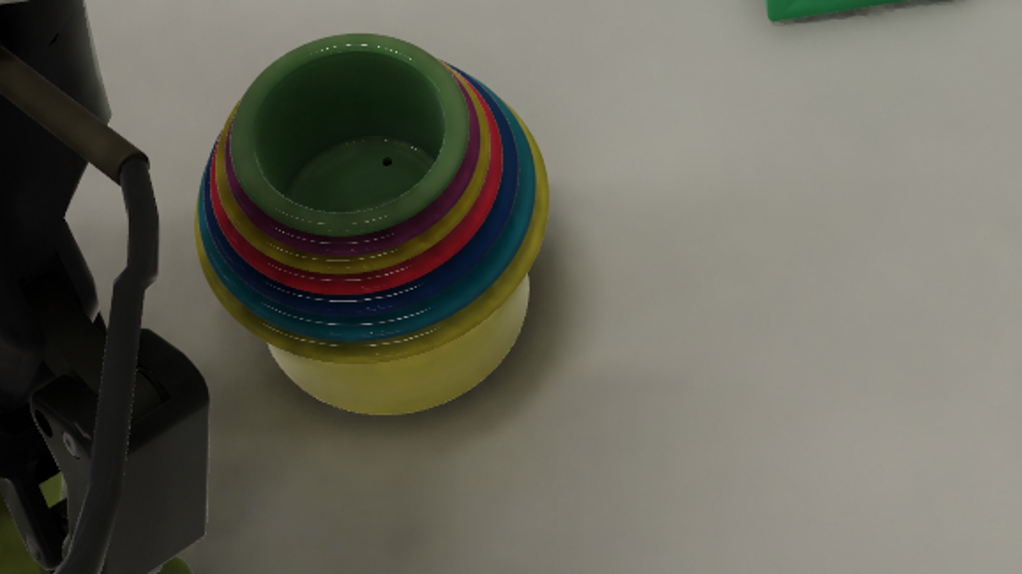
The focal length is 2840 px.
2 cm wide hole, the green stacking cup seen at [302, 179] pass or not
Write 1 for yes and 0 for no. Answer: 0
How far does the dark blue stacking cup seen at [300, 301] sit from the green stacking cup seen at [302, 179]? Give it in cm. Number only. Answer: 4.6
